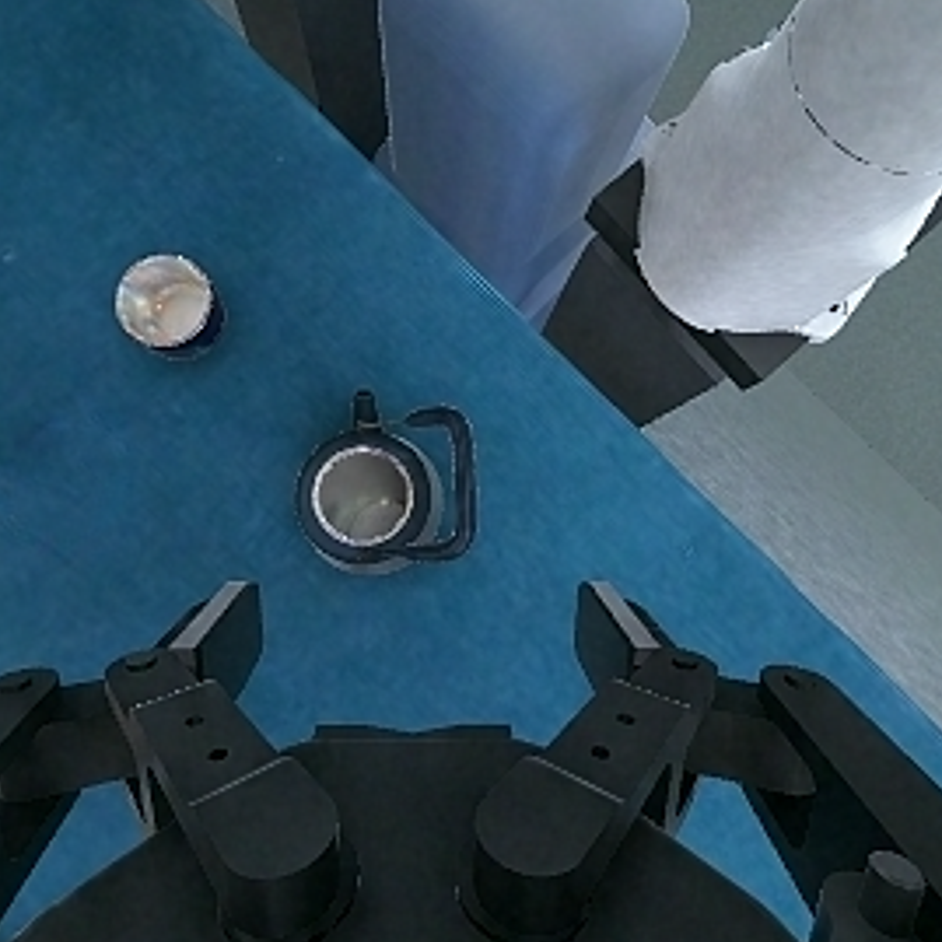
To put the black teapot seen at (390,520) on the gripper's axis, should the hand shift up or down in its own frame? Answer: down
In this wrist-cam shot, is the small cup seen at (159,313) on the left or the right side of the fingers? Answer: left
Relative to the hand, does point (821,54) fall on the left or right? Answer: right
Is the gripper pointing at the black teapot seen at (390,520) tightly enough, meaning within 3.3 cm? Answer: no
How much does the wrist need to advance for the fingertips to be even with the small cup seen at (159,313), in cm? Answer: 26.6 cm
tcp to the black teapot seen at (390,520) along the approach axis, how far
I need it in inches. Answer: 8.6 in
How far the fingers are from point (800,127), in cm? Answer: 27.5 cm
